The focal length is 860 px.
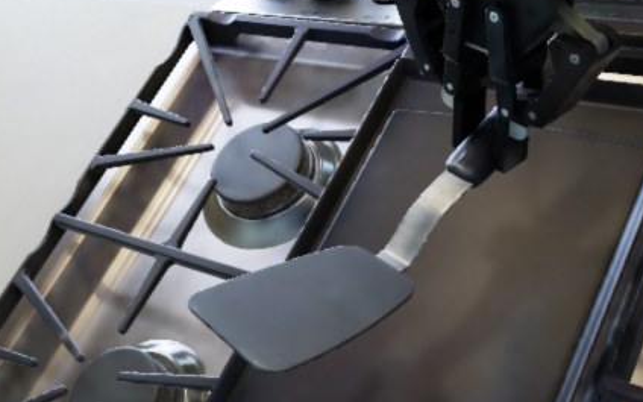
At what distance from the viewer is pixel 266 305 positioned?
45.6 cm

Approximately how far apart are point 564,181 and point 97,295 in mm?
435

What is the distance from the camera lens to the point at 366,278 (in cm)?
48.6

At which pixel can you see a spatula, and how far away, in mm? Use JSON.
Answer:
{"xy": [348, 301], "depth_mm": 466}

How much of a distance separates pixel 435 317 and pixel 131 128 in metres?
0.40

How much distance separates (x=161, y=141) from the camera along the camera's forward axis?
83.6 centimetres

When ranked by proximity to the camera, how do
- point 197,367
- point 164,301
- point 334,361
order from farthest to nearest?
point 164,301
point 197,367
point 334,361

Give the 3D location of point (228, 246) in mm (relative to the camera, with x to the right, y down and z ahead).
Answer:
(-84, 41, 769)

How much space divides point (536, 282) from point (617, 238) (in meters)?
0.06

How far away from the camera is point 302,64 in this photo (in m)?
0.82

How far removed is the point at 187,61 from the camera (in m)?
0.87

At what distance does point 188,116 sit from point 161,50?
4.35 inches

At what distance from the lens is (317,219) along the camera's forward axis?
617 millimetres

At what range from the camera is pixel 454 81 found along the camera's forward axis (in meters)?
0.49

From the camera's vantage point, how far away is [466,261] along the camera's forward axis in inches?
22.11

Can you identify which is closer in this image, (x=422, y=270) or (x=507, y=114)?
(x=507, y=114)

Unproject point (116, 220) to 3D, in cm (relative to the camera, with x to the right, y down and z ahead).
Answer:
(-19.4, 1.9, 80.1)

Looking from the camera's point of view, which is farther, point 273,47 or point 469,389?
point 273,47
